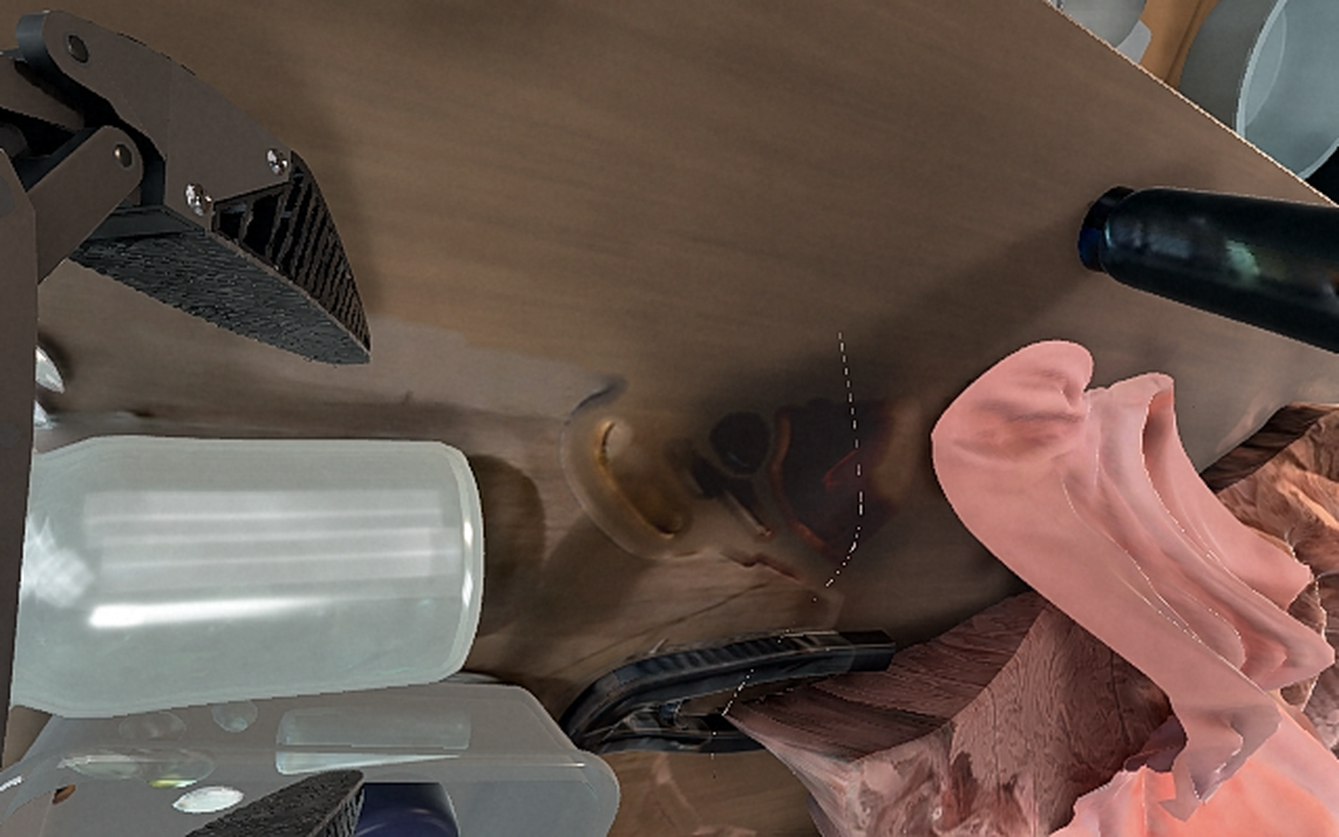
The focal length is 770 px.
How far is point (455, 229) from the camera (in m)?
0.217
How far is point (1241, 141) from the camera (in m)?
0.352
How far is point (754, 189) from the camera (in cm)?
25.3
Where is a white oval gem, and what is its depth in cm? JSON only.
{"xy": [212, 796], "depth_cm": 24.5}
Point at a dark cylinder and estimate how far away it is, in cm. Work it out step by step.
Location: (1252, 239)
Edges: (1203, 311), (1240, 195)
Size in the image = sqrt((1240 - 1203)^2 + (311 - 195)^2) = 122 px
Real size: about 4.3 cm
Depth = focal length * real size / size in the image = 770 * 4.3 / 122 = 27.1 cm
